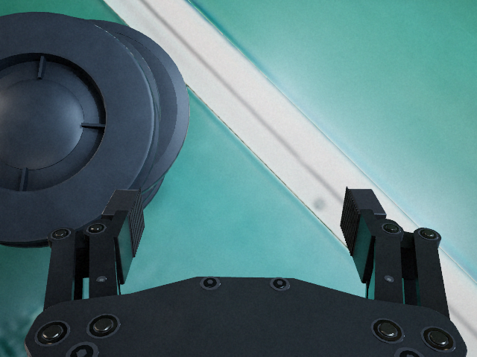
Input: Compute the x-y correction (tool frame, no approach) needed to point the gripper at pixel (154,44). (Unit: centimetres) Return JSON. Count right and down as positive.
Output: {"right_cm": -5.0, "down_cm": -3.0}
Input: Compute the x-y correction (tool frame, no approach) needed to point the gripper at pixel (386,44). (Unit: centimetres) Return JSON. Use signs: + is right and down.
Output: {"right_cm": 11.5, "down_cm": -1.2}
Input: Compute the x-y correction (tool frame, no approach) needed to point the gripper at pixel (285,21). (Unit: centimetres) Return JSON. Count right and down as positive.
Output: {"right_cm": 3.6, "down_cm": -2.8}
